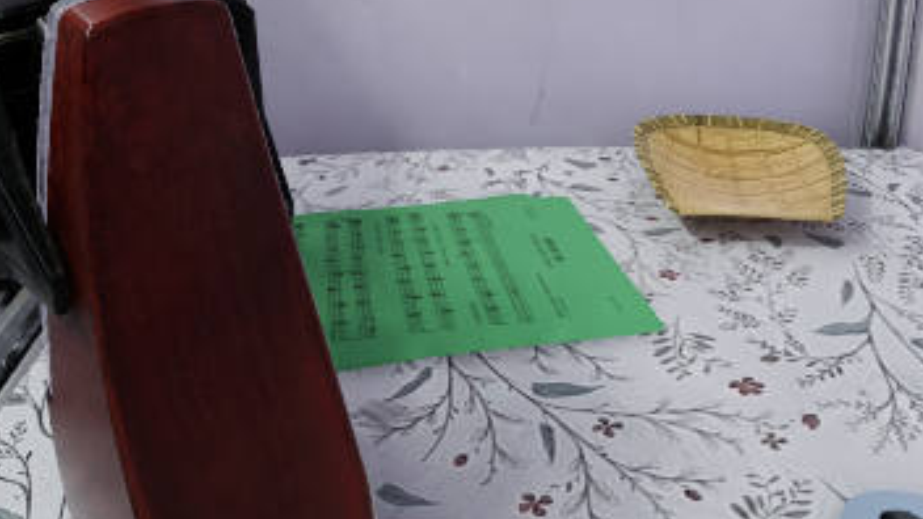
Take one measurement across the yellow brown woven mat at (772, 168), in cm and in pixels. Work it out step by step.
Physical size ≈ 15.6 cm
Edge pixels: (640, 161), (846, 172)
Size in pixels = sqrt((846 - 640)^2 + (172 - 161)^2) = 206 px
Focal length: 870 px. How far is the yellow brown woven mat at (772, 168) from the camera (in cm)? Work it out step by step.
Distance from the camera = focal length * physical size / size in pixels = 870 * 15.6 / 206 = 65.9 cm
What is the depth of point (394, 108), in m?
0.80
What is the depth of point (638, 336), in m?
0.46
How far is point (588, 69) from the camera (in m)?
0.80
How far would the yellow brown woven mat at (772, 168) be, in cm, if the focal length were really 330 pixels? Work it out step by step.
Distance from the camera = focal length * physical size / size in pixels = 330 * 15.6 / 206 = 25.0 cm
